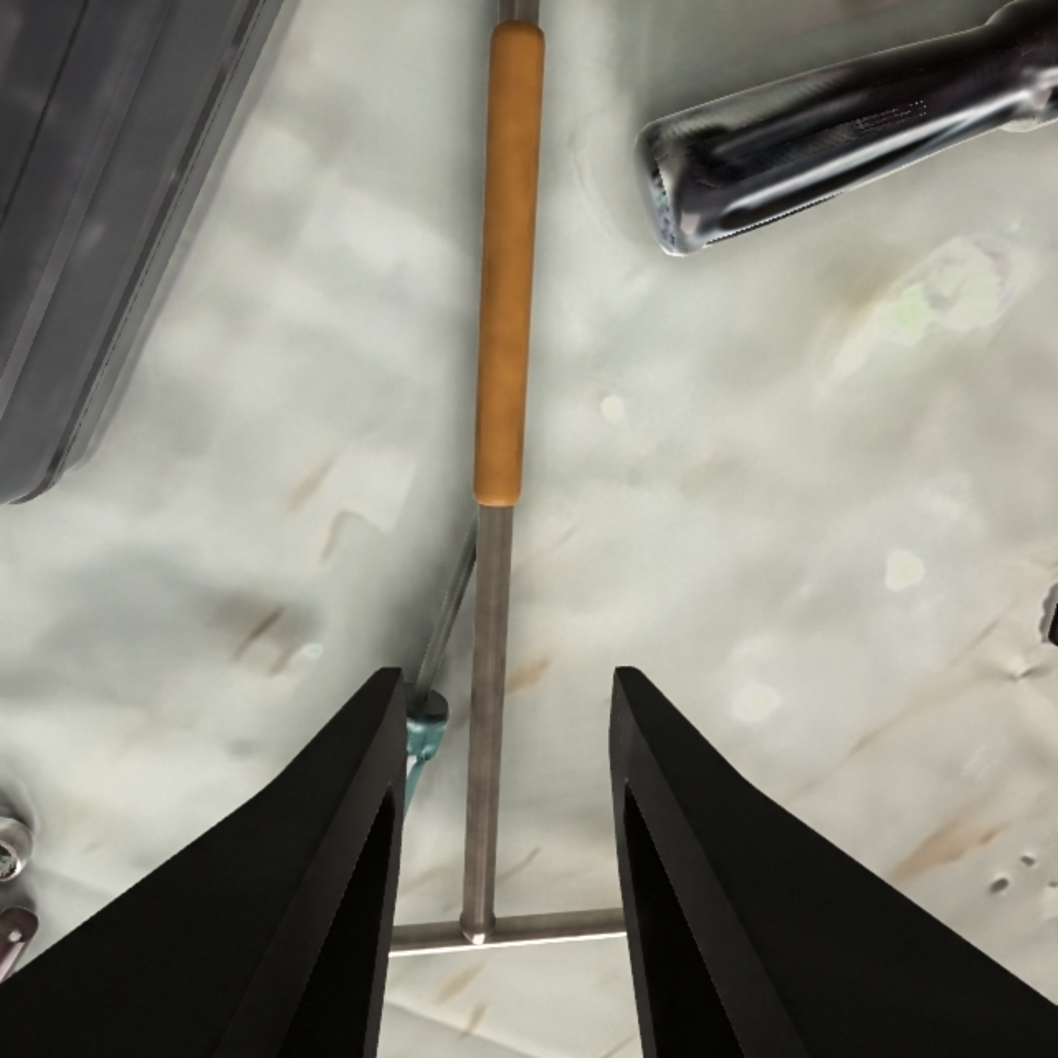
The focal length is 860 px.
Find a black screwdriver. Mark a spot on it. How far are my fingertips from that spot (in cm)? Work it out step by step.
Where the fingertips would meet: pixel (508, 702), depth ≈ 11.5 cm
Black screwdriver: pixel (829, 147), depth ≈ 16.1 cm
Ahead = object depth - fingertip depth = 16.1 - 11.5 = 4.6 cm
Right of the fingertips ≈ 5.9 cm
Down from the fingertips ≈ -9.5 cm
Total distance = √(ahead² + right² + down²) = √(4.6² + 5.9² + (-9.5)²) = 12.1 cm
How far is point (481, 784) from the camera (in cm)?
20.7
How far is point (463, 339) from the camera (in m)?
0.195
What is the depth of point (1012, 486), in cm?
21.0
